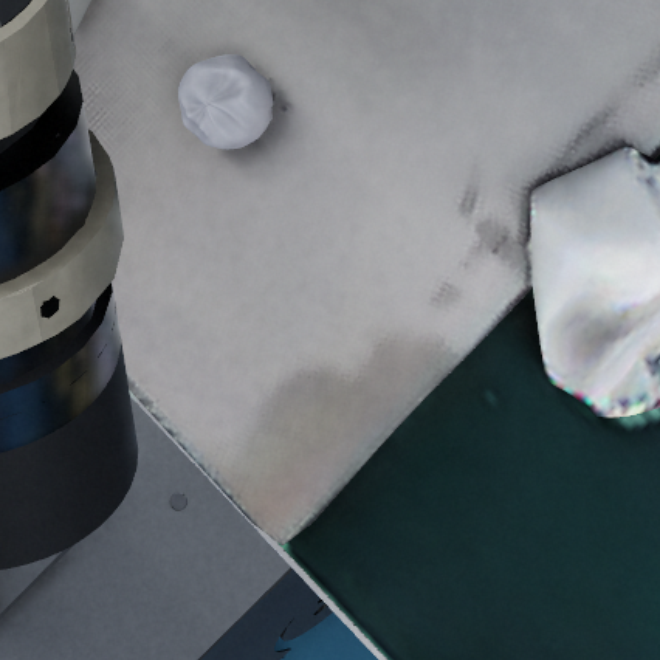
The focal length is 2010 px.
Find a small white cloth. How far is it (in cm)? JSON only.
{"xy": [651, 268], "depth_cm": 82.7}
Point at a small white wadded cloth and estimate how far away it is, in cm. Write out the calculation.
Pixel: (228, 121)
Opposite edges: (225, 54), (225, 148)
Apparent size = 148 - 54 = 94 px
Physical size ≈ 3.9 cm
Distance from the camera = focal length * physical size / apparent size = 2010 * 3.9 / 94 = 83.4 cm
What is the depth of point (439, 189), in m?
0.851
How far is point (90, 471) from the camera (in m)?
0.386
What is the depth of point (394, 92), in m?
0.857
